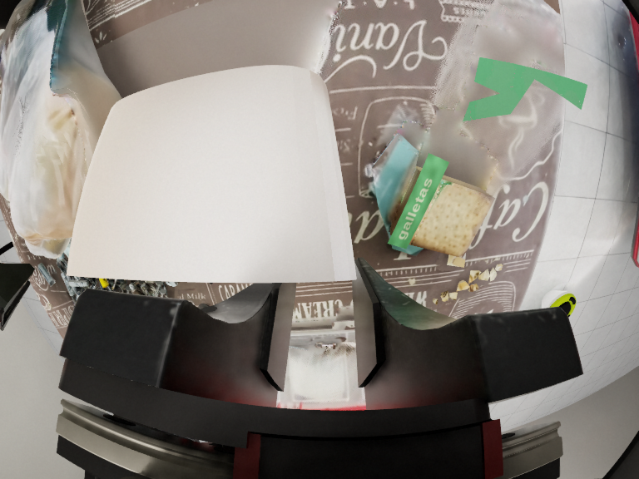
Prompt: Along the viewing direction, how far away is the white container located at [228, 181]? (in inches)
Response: I'd estimate 3.7 inches.

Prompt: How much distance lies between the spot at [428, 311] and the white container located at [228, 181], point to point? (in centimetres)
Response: Around 7.8 centimetres.

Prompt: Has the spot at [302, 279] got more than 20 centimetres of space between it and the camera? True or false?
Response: False

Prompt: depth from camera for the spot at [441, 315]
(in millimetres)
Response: 70 millimetres.

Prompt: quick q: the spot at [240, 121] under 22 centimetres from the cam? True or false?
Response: True

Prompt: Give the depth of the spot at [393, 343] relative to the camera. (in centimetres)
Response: Close to 6.9 centimetres.

